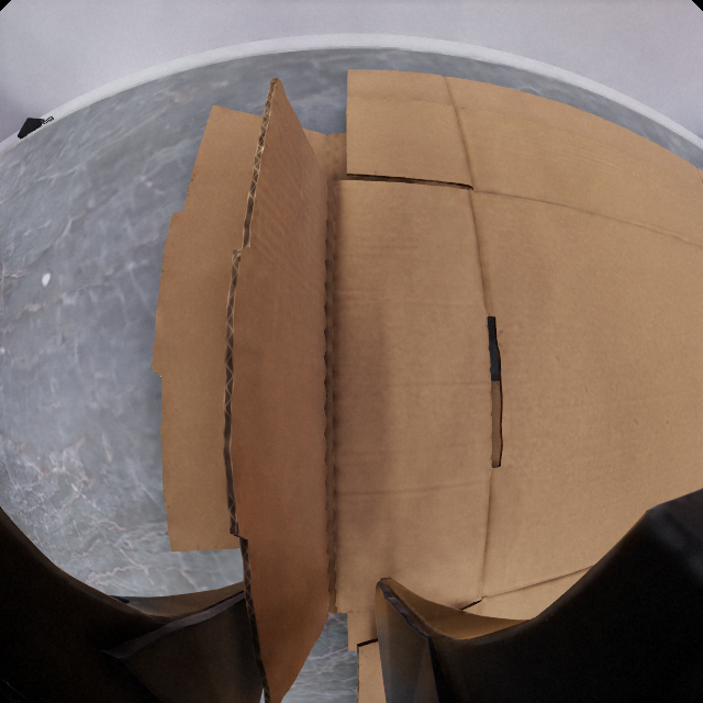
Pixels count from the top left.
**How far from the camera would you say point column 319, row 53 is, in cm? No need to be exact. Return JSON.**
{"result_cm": 15}

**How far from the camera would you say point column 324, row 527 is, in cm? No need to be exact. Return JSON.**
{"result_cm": 11}

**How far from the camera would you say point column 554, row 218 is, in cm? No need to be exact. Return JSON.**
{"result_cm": 13}

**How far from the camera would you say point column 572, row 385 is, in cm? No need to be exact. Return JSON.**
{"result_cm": 12}

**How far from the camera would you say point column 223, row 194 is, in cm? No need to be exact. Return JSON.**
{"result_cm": 11}

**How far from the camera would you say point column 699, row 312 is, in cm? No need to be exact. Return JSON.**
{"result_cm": 13}

